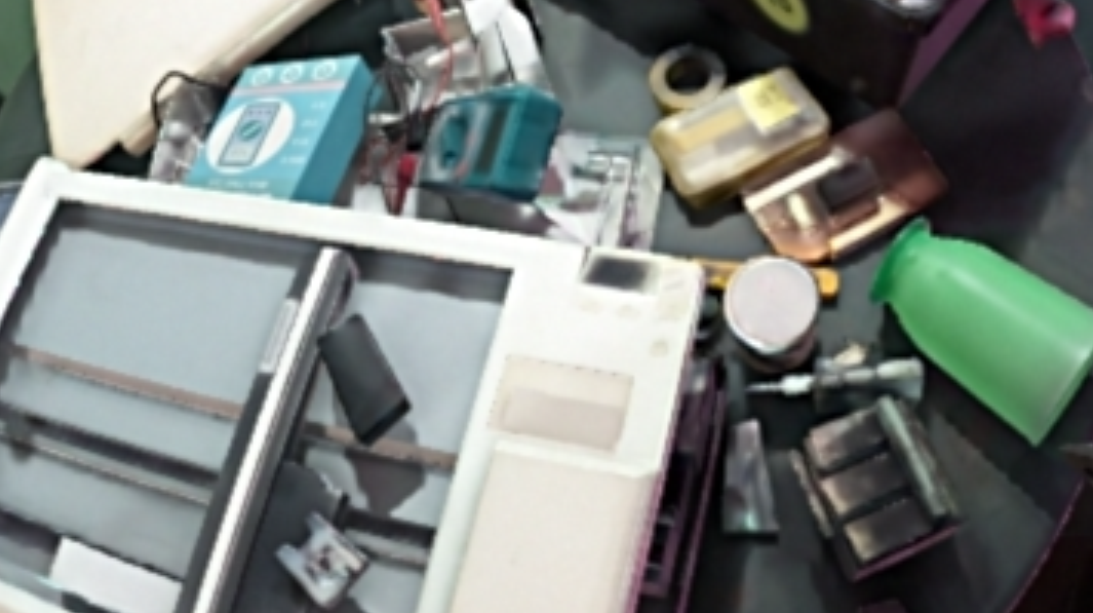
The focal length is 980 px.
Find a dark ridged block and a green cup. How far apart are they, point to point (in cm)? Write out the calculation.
Dark ridged block: at (875, 469), depth: about 47.3 cm
Green cup: at (1005, 331), depth: about 48.6 cm
Offset in the image plane: about 10.0 cm
Depth offset = 48.6 - 47.3 = 1.3 cm
Distance = sqrt(offset in the image plane^2 + depth offset^2) = sqrt(10.0^2 + 1.3^2) = 10.1 cm
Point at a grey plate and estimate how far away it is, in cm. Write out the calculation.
Position in the image: (740, 491)
Opposite edges: (749, 422), (749, 532)
Span in pixels = 532 - 422 = 110 px
Physical span: about 6.4 cm
Distance from the camera = focal length * physical span / span in pixels = 980 * 6.4 / 110 = 57.0 cm
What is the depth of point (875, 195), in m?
0.60
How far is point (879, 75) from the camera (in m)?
0.59
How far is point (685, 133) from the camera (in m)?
0.63
